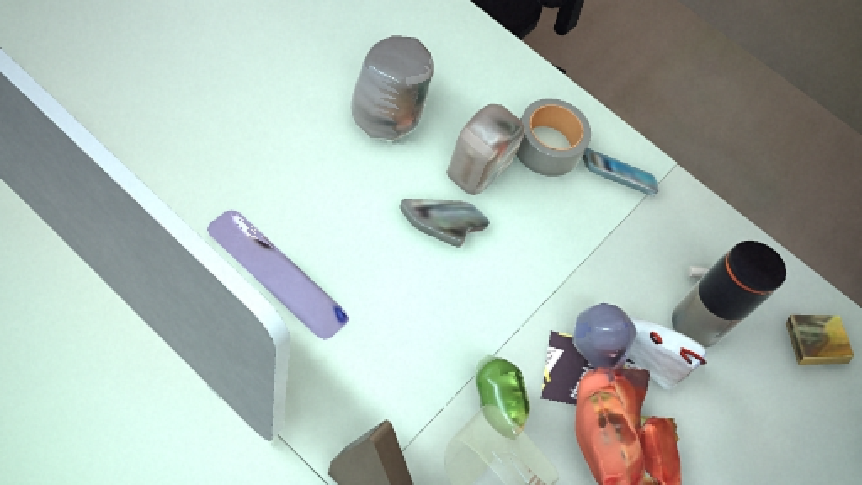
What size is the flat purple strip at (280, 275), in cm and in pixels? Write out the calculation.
Physical span ≈ 21.7 cm
Opposite edges: (218, 217), (338, 330)
Span in pixels = √((338 - 218)² + (330 - 217)²) = 165 px
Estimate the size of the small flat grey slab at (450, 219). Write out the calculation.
Physical span ≈ 11.0 cm
Opposite edges: (402, 199), (477, 231)
Span in pixels = √((477 - 402)² + (231 - 199)²) = 82 px
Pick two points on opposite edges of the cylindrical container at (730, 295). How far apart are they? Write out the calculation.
Physical span ≈ 7.1 cm
Opposite edges: (707, 272), (749, 314)
Span in pixels = √((749 - 707)² + (314 - 272)²) = 59 px
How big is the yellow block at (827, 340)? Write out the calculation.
Physical span ≈ 7.7 cm
Opposite edges: (791, 340), (848, 340)
Span in pixels = 848 - 791 = 57 px
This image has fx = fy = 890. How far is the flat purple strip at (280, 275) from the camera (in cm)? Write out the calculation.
Depth = focal length · physical span / span in pixels = 890 · 21.7 / 165 = 117.0 cm
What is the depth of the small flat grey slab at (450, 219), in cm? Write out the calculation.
Depth = focal length · physical span / span in pixels = 890 · 11.0 / 82 = 119.4 cm
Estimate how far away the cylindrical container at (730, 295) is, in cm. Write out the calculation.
Depth = focal length · physical span / span in pixels = 890 · 7.1 / 59 = 107.1 cm
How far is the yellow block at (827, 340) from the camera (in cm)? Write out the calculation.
Depth = focal length · physical span / span in pixels = 890 · 7.7 / 57 = 120.2 cm
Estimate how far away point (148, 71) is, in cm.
124.0
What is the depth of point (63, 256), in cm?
108.4
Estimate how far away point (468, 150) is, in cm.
116.5
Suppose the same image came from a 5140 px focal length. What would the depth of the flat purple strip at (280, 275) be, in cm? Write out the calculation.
Depth = focal length · physical span / span in pixels = 5140 · 21.7 / 165 = 676.0 cm
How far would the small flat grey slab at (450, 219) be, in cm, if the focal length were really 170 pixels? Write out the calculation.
Depth = focal length · physical span / span in pixels = 170 · 11.0 / 82 = 22.8 cm
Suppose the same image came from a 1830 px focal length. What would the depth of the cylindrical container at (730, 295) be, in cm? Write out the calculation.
Depth = focal length · physical span / span in pixels = 1830 · 7.1 / 59 = 220.2 cm
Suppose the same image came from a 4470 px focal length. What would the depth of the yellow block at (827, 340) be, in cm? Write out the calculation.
Depth = focal length · physical span / span in pixels = 4470 · 7.7 / 57 = 603.8 cm
